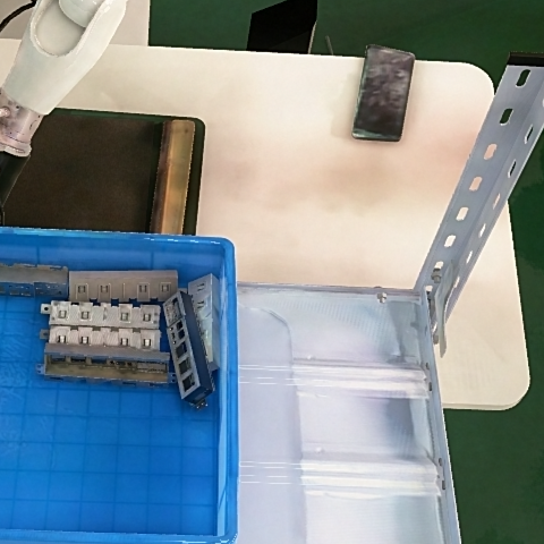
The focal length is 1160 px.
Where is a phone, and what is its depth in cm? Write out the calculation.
Pixel: (382, 100)
Edges: (359, 90), (407, 99)
Apparent size = √((407 - 359)² + (99 - 90)²) = 49 px
Actual size ≈ 7.5 cm
Distance = focal length × actual size / apparent size = 1160 × 7.5 / 49 = 177.6 cm
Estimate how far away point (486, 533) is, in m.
2.14
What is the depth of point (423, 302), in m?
1.25
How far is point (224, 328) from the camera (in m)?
1.17
